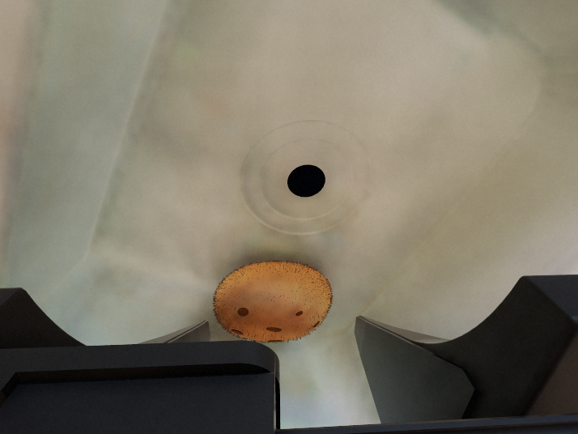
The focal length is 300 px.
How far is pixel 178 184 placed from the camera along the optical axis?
140mm

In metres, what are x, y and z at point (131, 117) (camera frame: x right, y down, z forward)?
(-0.061, -0.040, 0.118)

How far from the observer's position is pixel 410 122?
0.424 ft

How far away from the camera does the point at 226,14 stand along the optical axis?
102mm

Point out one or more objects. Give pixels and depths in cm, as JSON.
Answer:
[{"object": "orange-brown spotted oval food", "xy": [267, 301], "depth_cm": 13.9}]

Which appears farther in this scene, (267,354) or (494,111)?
(494,111)

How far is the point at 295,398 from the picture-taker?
0.173m

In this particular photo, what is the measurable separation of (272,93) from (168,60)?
40 millimetres

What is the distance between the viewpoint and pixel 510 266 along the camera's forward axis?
0.403 ft

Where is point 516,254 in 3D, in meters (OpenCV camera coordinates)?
(0.093, 0.014, 0.122)

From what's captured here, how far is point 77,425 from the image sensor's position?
0.034 meters

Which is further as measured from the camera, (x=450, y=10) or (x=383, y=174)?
(x=383, y=174)

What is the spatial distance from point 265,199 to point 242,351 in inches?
4.48

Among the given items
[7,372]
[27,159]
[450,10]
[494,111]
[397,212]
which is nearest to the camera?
[7,372]

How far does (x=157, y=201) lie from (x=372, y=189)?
10.3 cm

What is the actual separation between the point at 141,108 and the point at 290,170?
66 mm

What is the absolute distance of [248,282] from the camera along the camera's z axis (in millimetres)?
141

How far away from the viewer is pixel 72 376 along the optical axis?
0.124 feet
